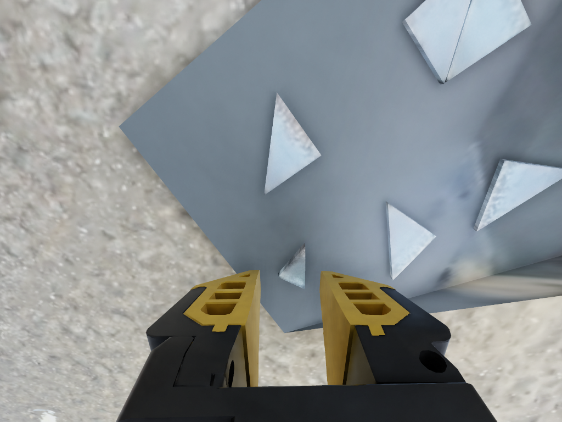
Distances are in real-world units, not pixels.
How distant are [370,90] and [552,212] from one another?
0.109 metres

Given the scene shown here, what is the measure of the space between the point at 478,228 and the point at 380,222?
4.6 centimetres

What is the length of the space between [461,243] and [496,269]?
0.090 feet

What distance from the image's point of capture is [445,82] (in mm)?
104

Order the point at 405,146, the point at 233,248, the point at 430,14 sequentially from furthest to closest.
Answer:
the point at 233,248 > the point at 405,146 > the point at 430,14

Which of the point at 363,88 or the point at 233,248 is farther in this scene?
the point at 233,248

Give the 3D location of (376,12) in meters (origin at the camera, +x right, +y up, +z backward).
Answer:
(0.036, 0.074, -0.098)

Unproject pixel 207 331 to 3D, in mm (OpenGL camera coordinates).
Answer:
(-19, -32, -69)

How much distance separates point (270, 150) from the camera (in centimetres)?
11.4

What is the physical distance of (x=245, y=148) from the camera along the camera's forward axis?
0.117m

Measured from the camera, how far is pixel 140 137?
0.378ft

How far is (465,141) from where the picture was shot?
0.379 ft

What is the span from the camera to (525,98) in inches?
4.27

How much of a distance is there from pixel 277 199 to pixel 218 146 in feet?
0.119

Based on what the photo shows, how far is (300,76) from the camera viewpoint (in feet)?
0.349

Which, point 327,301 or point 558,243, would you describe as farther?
point 558,243

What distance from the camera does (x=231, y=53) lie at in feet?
0.338
